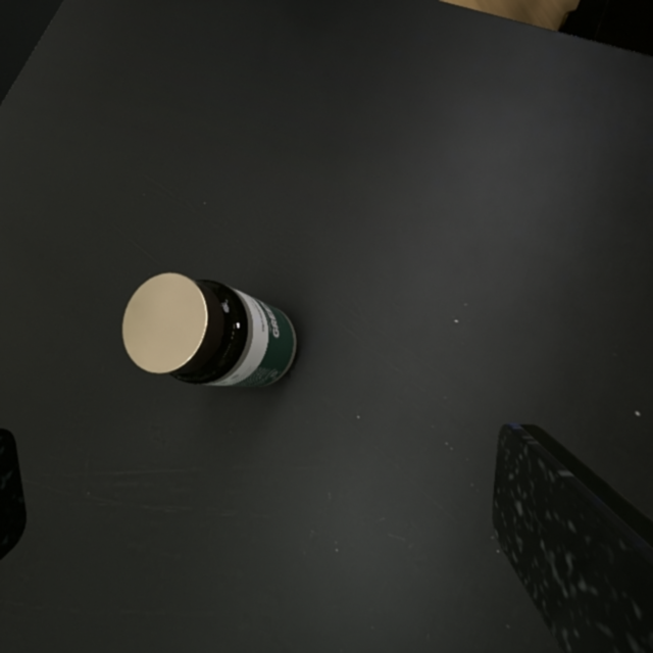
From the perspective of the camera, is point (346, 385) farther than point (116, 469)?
No

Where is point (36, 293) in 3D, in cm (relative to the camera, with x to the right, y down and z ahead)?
(-29.1, -3.3, 41.8)

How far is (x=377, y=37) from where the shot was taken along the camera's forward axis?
1.118 ft

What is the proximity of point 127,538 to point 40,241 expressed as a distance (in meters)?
0.30

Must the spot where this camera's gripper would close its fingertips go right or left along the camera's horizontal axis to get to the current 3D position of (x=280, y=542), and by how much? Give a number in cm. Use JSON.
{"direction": "left", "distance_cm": 2.1}

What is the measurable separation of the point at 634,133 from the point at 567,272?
100 millimetres

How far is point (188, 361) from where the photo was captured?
0.21 m

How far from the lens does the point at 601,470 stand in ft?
0.81

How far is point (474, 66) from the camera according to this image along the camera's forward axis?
1.019ft

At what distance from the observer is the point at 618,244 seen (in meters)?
0.26

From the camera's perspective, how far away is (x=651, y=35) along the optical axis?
0.42 metres

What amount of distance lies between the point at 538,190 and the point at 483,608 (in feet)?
0.89

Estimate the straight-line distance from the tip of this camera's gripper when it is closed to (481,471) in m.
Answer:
0.22

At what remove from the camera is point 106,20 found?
44.9 centimetres

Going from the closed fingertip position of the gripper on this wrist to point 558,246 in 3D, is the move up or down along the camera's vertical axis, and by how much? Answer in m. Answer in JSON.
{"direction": "up", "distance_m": 0.077}

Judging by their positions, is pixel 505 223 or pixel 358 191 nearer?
pixel 505 223

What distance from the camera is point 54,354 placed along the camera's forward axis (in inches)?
15.65

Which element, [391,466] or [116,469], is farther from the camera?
[116,469]

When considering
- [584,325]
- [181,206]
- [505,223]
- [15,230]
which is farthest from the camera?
[15,230]

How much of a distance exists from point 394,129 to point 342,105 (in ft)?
0.17

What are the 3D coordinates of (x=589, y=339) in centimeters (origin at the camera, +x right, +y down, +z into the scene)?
(16.3, 0.8, 26.0)

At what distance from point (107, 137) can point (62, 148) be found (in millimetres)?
60

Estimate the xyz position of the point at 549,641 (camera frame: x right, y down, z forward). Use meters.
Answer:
(0.129, 0.183, 0.242)

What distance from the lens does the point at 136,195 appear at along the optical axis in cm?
39.6

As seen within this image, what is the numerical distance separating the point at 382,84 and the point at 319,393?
249mm

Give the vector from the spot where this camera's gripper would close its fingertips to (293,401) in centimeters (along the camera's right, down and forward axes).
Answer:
(-1.3, 3.2, 22.7)

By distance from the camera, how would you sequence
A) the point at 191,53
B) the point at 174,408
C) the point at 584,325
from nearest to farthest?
the point at 584,325, the point at 174,408, the point at 191,53
